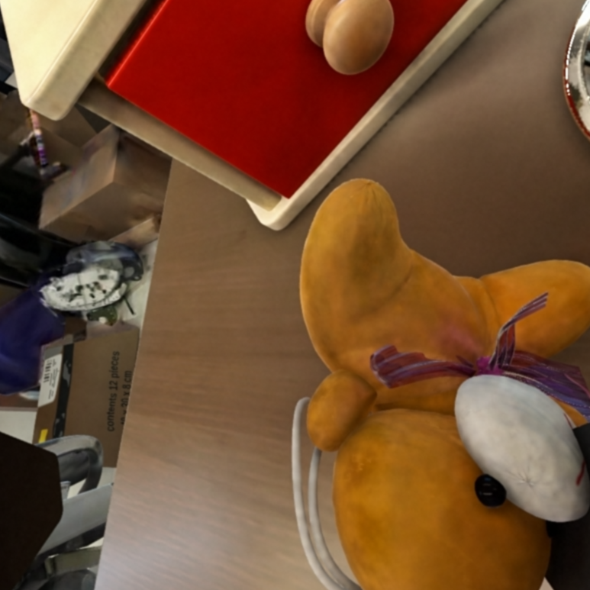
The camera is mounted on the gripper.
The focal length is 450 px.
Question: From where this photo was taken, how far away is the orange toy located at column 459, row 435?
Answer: 6.3 cm.

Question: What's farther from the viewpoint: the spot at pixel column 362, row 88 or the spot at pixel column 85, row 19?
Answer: The spot at pixel column 362, row 88.

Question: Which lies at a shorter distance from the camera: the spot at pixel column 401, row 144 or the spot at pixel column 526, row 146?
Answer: The spot at pixel column 526, row 146.

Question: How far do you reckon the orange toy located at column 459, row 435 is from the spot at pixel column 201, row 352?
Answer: 16.3 cm.

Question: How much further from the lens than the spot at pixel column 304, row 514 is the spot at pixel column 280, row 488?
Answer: 10.2 cm.

